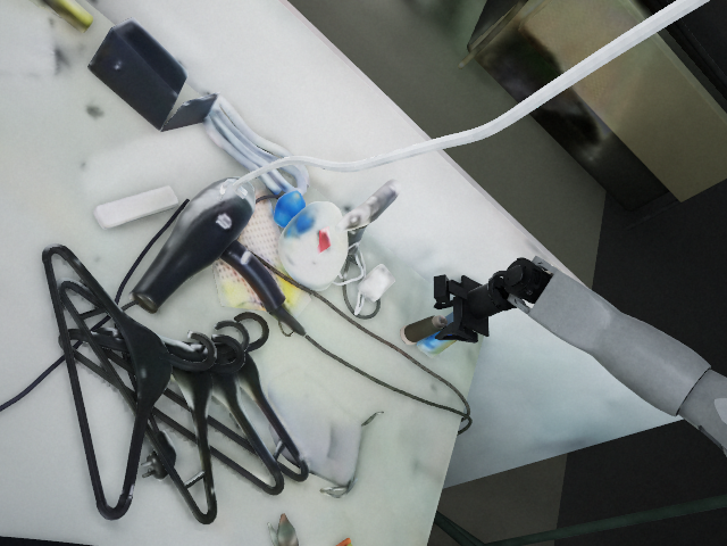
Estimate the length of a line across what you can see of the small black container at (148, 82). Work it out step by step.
True size ≈ 11.0 cm
Endpoints: (130, 105), (172, 56)
Apparent size = √((172 - 130)² + (105 - 56)²) = 65 px
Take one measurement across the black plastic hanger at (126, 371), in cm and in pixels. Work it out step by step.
True size ≈ 20.6 cm
Endpoints: (70, 384), (215, 352)
Apparent size = √((215 - 70)² + (384 - 352)²) = 148 px
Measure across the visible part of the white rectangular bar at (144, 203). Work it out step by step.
True size ≈ 13.2 cm
Endpoints: (96, 218), (175, 195)
Apparent size = √((175 - 96)² + (218 - 195)²) = 82 px
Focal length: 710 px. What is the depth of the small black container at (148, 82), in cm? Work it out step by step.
Distance = focal length × true size / apparent size = 710 × 11.0 / 65 = 120.2 cm
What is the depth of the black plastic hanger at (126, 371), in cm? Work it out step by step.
Distance = focal length × true size / apparent size = 710 × 20.6 / 148 = 98.8 cm
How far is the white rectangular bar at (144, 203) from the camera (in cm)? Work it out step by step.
Distance = focal length × true size / apparent size = 710 × 13.2 / 82 = 114.3 cm
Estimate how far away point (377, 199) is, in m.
1.240
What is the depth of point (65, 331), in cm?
96.6
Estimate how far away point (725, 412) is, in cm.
100.3
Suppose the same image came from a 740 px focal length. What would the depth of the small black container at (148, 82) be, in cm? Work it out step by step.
Distance = focal length × true size / apparent size = 740 × 11.0 / 65 = 125.2 cm
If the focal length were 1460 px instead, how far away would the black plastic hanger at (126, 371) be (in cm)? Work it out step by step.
Distance = focal length × true size / apparent size = 1460 × 20.6 / 148 = 203.2 cm
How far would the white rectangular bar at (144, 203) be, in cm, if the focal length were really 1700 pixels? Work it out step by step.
Distance = focal length × true size / apparent size = 1700 × 13.2 / 82 = 273.7 cm
